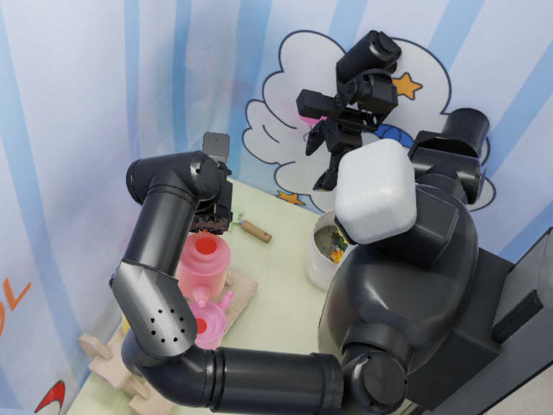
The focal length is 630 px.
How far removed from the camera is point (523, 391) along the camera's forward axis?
2367 millimetres

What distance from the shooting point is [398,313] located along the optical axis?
2.986ft

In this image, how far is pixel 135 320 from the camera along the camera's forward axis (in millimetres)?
759

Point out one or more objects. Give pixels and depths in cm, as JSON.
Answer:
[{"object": "garden trowel", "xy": [258, 235], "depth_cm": 165.1}]

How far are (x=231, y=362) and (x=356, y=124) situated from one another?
23.10 inches

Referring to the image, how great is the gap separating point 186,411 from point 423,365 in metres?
0.574

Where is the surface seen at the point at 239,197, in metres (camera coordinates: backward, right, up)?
(-1.737, -0.102, 0.029)

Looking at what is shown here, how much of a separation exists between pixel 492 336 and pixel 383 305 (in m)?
0.183

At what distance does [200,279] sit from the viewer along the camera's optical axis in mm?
1180

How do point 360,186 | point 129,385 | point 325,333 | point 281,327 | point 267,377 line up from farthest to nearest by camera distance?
point 281,327
point 129,385
point 325,333
point 360,186
point 267,377

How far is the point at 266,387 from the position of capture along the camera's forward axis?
0.813 meters

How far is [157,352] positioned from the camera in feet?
2.458

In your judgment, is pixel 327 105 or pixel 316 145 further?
pixel 316 145

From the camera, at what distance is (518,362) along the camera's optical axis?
96.0 cm

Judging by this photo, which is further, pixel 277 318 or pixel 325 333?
pixel 277 318

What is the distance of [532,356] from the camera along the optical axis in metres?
0.935

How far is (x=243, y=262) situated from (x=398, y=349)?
0.768m

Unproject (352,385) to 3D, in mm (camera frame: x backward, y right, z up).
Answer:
(-848, 102, -239)
